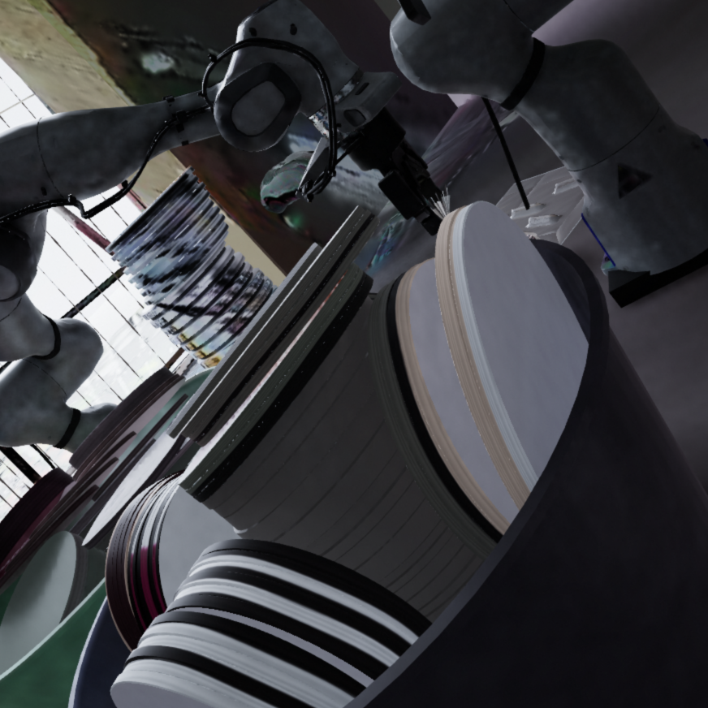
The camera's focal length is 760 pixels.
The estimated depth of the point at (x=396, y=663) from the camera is 12.5 inches.
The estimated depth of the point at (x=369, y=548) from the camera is 18.1 inches.
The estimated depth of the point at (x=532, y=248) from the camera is 20.0 inches.
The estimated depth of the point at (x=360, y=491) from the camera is 17.6 inches.
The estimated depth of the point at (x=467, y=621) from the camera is 12.9 inches.
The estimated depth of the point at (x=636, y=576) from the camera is 15.1 inches.
